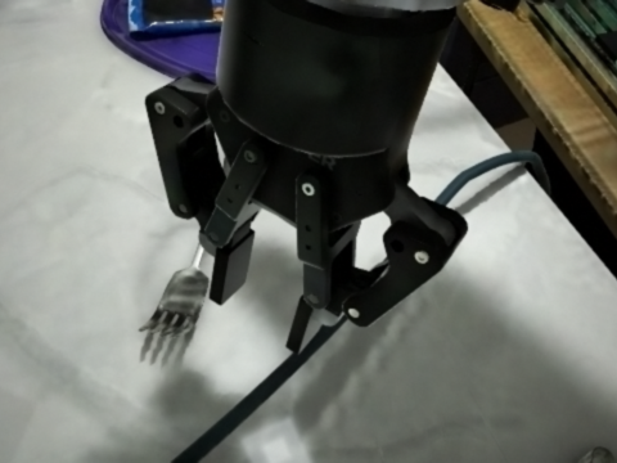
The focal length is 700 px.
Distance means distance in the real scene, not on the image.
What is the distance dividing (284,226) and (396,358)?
0.392 feet

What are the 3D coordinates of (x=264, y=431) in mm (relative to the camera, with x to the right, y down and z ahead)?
(-25, 114, 398)

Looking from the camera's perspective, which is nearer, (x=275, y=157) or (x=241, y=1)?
(x=241, y=1)

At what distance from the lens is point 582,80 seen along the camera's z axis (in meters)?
0.868

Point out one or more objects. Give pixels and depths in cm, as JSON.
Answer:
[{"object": "metal fork", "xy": [179, 297], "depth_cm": 44.1}]

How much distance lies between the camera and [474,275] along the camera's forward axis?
47.0 cm

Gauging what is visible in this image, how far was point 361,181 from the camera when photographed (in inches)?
9.81

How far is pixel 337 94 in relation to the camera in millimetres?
211

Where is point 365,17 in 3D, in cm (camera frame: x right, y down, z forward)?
(1.7, -6.3, 20.6)

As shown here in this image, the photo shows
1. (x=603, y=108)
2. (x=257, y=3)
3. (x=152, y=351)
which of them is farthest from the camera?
(x=603, y=108)

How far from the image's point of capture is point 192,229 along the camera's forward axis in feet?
1.559

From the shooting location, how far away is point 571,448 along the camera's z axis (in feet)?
1.330

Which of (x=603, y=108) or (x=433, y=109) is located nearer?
(x=433, y=109)

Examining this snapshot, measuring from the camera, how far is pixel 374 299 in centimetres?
27.4

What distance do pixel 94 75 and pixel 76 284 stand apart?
0.193 meters

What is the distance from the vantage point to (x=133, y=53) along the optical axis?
0.566m

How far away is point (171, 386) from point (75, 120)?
22.9 cm

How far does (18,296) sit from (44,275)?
0.020 meters
